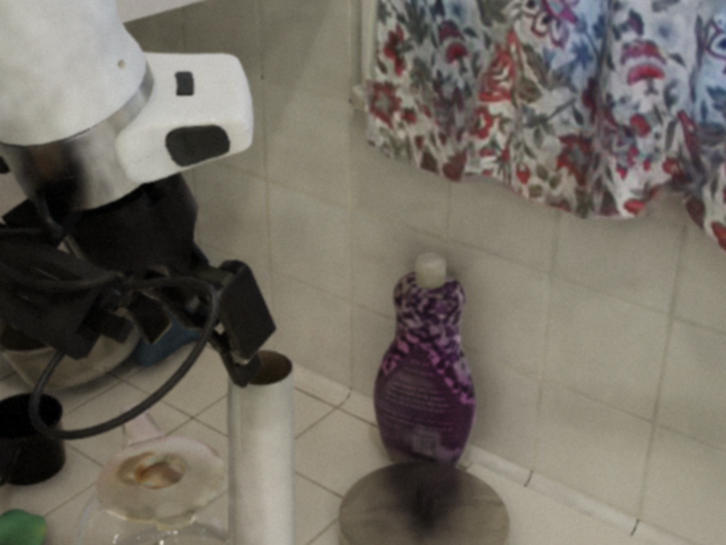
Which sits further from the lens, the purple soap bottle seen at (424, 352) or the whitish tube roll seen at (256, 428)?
The purple soap bottle
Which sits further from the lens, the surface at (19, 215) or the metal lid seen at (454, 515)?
The metal lid seen at (454, 515)
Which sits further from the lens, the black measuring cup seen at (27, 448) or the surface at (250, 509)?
The black measuring cup seen at (27, 448)
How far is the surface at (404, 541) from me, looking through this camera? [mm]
931mm
